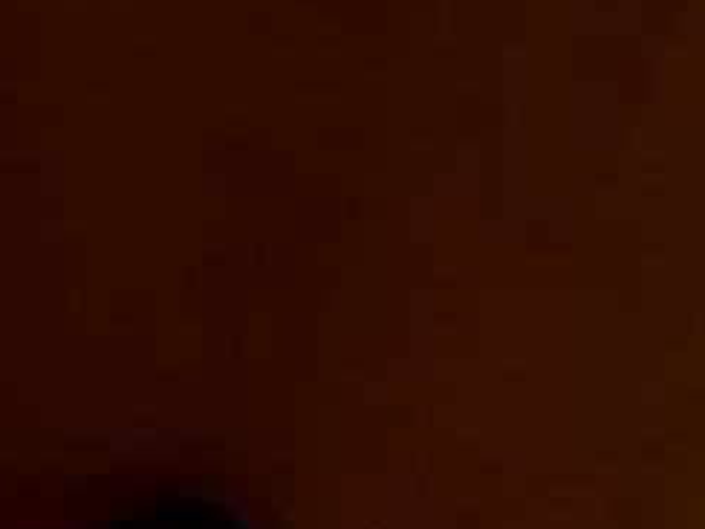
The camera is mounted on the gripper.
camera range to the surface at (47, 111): 0.097 meters.
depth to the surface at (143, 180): 0.105 meters.
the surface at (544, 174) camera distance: 0.148 meters.
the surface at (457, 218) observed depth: 0.137 meters.
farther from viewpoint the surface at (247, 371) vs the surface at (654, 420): The surface at (654, 420).
